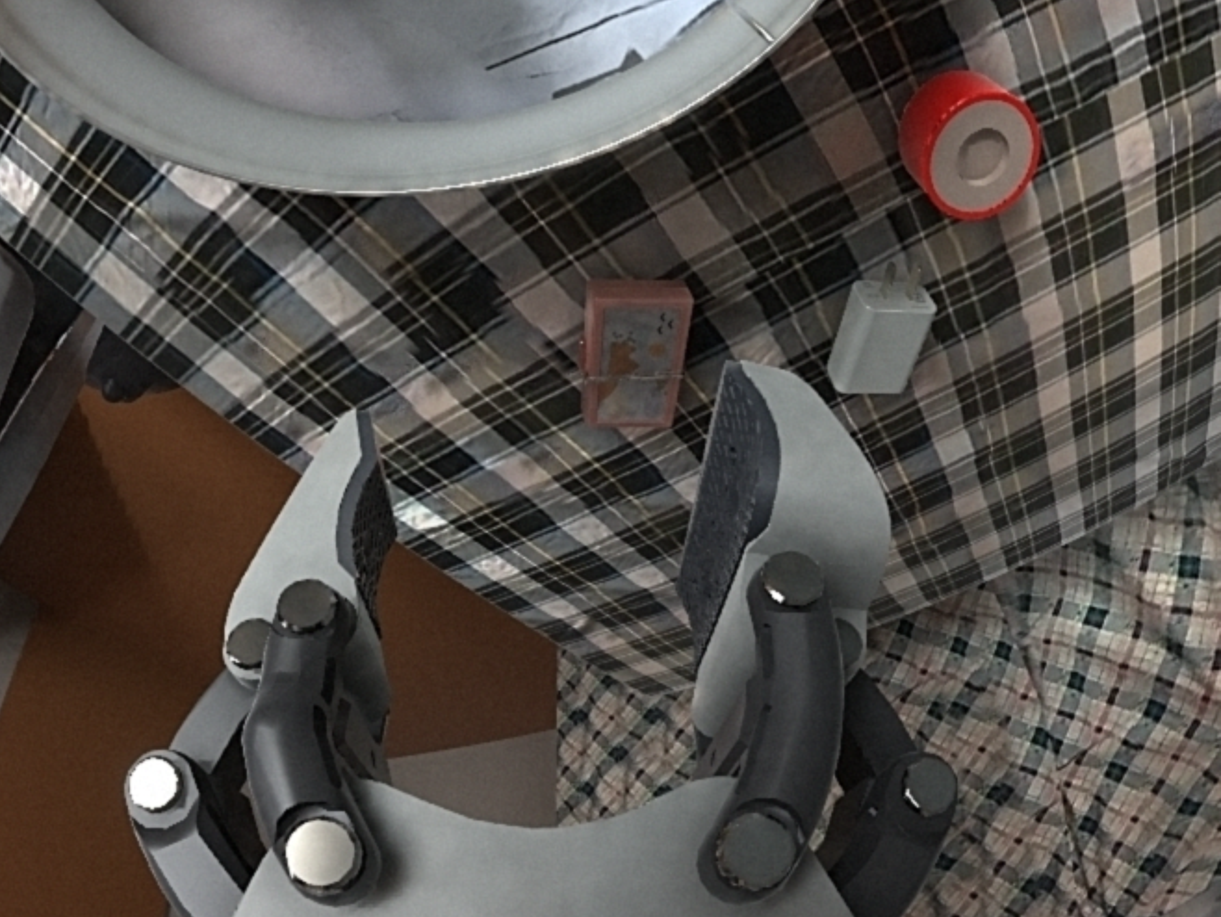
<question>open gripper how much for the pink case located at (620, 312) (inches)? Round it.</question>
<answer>2 in.</answer>
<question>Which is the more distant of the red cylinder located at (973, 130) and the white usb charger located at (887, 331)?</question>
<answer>The white usb charger.</answer>
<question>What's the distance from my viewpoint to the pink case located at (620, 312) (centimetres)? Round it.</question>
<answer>28 cm.</answer>
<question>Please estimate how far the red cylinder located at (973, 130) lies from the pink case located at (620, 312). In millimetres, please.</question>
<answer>154 mm.</answer>
